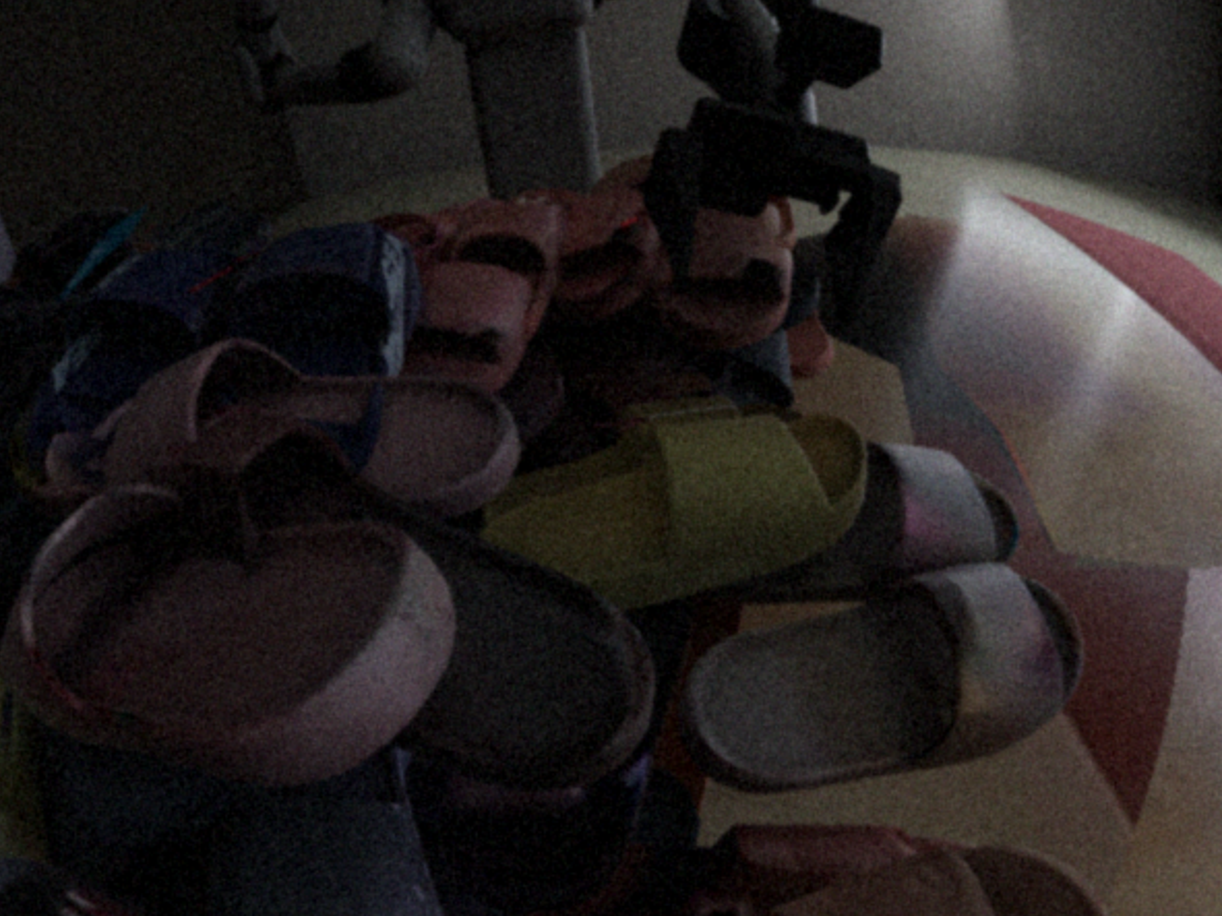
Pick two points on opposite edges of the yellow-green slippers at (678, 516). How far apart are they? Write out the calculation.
True span ≈ 9.1 cm
Edges: (653, 426), (699, 591)
Span in the image = √((699 - 653)² + (591 - 426)²) = 171 px
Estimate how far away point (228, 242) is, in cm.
59.4
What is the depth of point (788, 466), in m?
0.291
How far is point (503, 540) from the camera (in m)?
0.351
